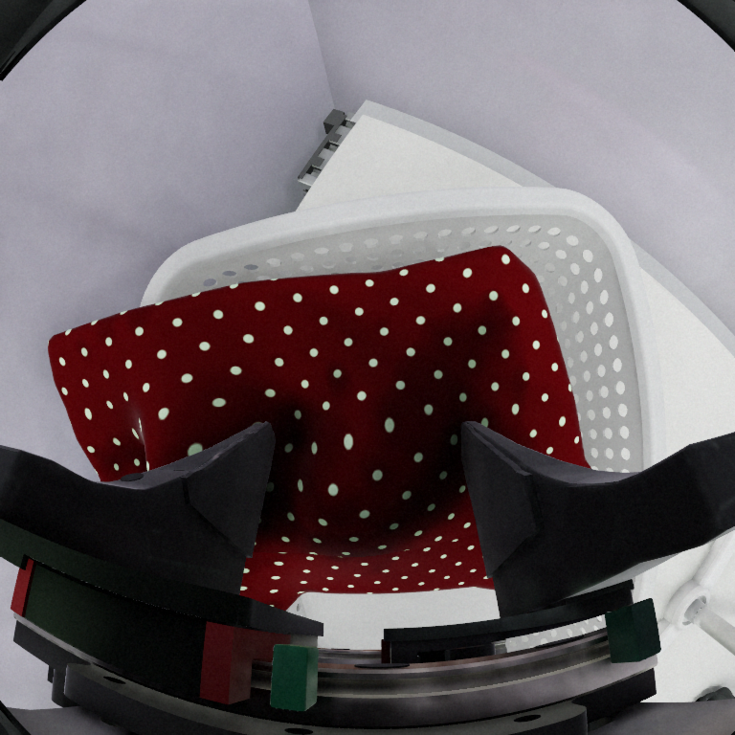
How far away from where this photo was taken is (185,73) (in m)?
0.13

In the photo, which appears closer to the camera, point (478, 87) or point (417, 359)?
point (417, 359)

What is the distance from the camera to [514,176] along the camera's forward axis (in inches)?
10.21

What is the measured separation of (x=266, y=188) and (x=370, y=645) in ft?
1.35

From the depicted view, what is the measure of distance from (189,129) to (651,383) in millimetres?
297

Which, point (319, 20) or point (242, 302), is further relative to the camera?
point (319, 20)

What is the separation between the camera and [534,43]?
13.5cm

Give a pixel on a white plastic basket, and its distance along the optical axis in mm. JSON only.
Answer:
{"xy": [608, 236], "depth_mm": 151}

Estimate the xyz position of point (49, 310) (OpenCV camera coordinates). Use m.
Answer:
(-0.172, -0.031, 0.139)

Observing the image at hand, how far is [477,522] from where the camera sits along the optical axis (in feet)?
0.40

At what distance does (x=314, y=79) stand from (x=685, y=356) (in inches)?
16.49

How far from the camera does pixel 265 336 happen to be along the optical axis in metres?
0.15

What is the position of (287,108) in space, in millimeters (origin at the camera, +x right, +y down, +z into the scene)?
(-66, -214, 239)

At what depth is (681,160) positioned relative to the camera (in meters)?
0.14

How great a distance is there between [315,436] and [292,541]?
0.156 ft

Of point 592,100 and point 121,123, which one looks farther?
point 592,100

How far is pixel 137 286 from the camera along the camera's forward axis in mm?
202

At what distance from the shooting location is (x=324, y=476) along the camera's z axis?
0.13 metres
